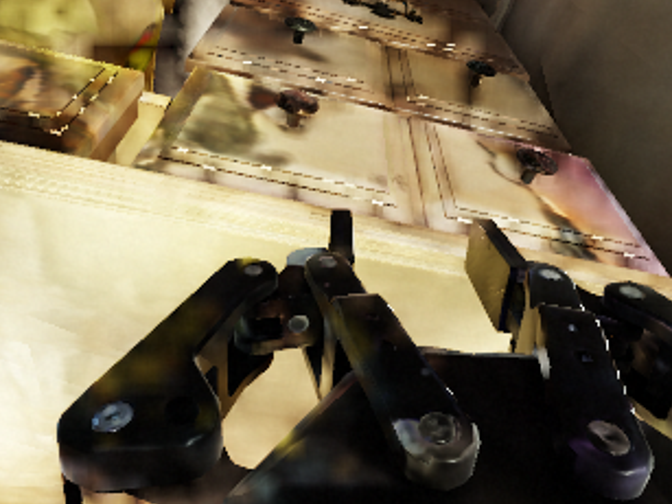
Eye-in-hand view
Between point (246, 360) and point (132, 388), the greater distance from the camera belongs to point (246, 360).
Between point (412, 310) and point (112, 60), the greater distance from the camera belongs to point (112, 60).
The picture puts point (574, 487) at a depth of 3 inches.
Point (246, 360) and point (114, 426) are 2 inches apart.
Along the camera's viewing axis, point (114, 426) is 3 inches out.
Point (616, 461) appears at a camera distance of 3 inches.
